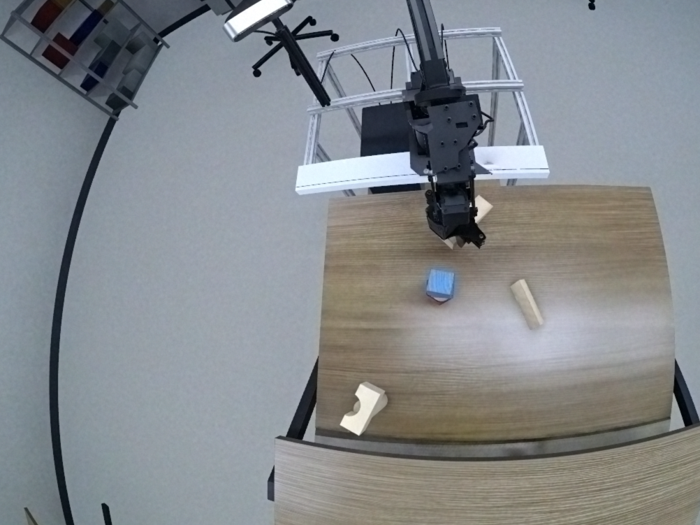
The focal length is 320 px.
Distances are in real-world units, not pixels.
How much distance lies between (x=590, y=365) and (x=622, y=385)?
0.07 meters

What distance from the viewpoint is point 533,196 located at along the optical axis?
47.1 centimetres

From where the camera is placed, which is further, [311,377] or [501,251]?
[311,377]

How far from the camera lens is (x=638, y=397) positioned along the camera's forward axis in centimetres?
32.9

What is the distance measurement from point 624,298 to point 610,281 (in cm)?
4.1

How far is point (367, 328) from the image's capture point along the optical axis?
508mm

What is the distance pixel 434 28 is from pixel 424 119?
10.01 inches

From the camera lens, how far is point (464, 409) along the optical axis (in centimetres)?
42.7

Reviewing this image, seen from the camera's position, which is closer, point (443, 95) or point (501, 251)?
point (443, 95)

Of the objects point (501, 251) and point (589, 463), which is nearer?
point (589, 463)

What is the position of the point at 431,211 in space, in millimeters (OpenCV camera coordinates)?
(94, -59, 358)

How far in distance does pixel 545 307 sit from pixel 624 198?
0.26m

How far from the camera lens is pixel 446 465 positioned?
301 millimetres

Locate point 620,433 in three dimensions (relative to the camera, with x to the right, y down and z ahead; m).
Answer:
(0.432, 0.273, 0.324)

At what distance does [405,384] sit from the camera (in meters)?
0.47

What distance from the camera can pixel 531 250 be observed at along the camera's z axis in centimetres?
45.3

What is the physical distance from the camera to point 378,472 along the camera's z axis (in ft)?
1.06
